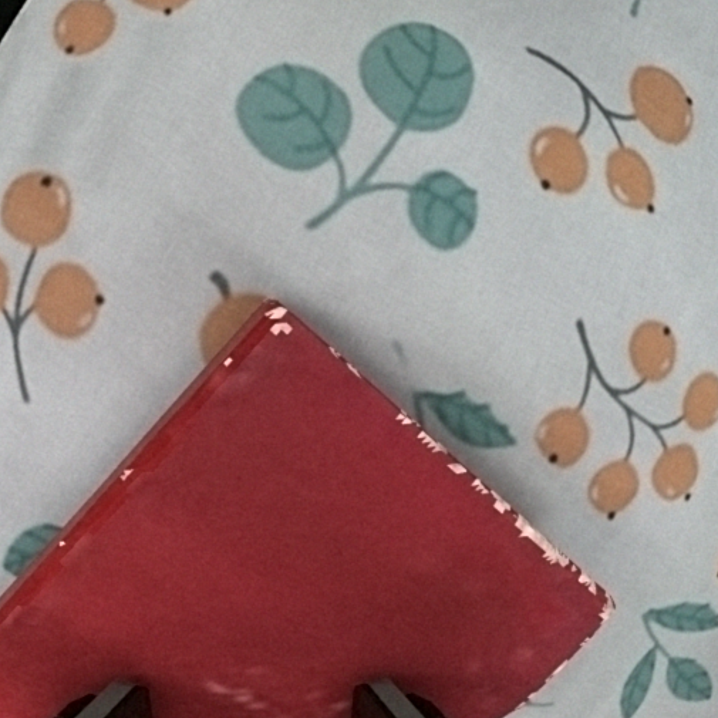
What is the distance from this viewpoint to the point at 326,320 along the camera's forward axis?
0.16 metres

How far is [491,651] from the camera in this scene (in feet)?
0.42

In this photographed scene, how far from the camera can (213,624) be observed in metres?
0.12

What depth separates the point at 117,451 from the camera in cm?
15.6

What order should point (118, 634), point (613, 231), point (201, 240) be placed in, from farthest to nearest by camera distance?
point (613, 231) > point (201, 240) > point (118, 634)

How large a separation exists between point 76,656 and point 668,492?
189 millimetres

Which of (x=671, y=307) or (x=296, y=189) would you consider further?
(x=671, y=307)

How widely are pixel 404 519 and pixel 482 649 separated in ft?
0.14

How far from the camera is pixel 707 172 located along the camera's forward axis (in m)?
0.18

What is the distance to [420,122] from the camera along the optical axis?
0.528 ft

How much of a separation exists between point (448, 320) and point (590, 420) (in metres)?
0.06

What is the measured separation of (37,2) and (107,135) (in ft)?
0.17

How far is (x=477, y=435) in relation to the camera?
0.17m

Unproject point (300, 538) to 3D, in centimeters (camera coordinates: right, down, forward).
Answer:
(-1.1, 3.6, 11.7)

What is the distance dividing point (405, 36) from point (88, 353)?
129 mm

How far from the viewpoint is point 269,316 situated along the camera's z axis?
111 millimetres

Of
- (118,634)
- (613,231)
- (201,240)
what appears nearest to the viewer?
(118,634)

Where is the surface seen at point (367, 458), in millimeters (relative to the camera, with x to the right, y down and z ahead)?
(2, 20, 118)

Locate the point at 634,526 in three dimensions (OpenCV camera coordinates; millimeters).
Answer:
(97, 60, 192)

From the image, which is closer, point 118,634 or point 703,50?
point 118,634

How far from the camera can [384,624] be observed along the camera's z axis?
0.12 meters

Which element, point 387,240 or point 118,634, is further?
point 387,240

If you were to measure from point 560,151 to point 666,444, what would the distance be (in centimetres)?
10.4
